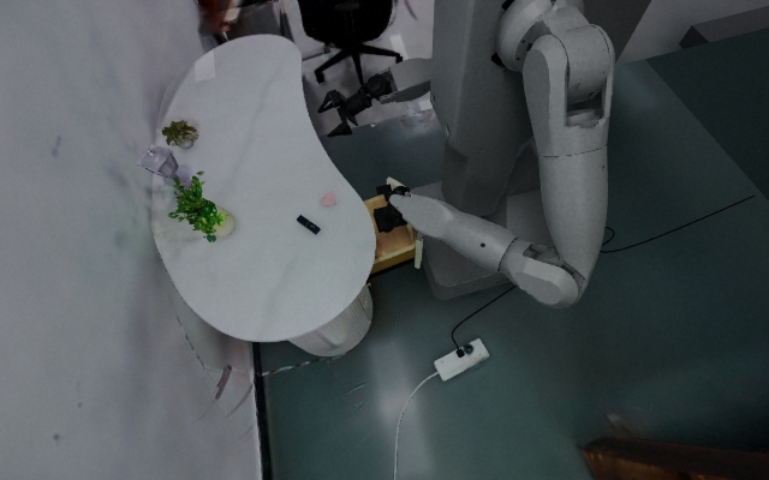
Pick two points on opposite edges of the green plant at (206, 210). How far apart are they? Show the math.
Real size ≈ 17.4 cm
Edges: (180, 194), (235, 228)
Size in pixels = √((235 - 180)² + (228 - 194)²) = 65 px
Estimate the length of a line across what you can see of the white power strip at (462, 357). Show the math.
Real size ≈ 23.0 cm
Edges: (438, 371), (485, 346)
Size in pixels = √((485 - 438)² + (371 - 346)²) = 53 px
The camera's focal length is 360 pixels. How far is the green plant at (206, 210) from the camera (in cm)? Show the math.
Distance from the camera = focal length × real size / size in pixels = 360 × 17.4 / 65 = 96.4 cm
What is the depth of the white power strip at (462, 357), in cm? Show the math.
Distance from the camera = focal length × real size / size in pixels = 360 × 23.0 / 53 = 156.2 cm
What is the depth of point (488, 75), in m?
0.761
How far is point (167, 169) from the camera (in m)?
1.009
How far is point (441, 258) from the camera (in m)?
1.533
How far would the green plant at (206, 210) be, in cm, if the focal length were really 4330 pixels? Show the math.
Distance from the camera = focal length × real size / size in pixels = 4330 × 17.4 / 65 = 1159.1 cm
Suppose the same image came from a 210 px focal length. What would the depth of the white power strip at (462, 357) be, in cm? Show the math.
Distance from the camera = focal length × real size / size in pixels = 210 × 23.0 / 53 = 91.1 cm
